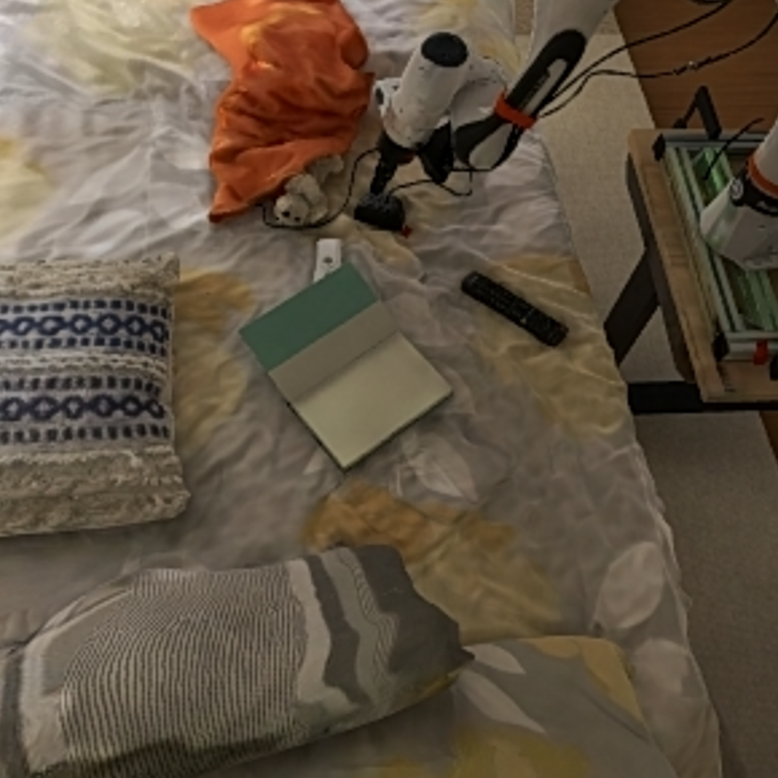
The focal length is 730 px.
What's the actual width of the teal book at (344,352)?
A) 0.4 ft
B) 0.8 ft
B
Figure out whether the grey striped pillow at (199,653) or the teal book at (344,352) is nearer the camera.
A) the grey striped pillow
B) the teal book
A
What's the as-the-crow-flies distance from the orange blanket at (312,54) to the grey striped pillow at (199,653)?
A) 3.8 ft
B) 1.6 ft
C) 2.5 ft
A
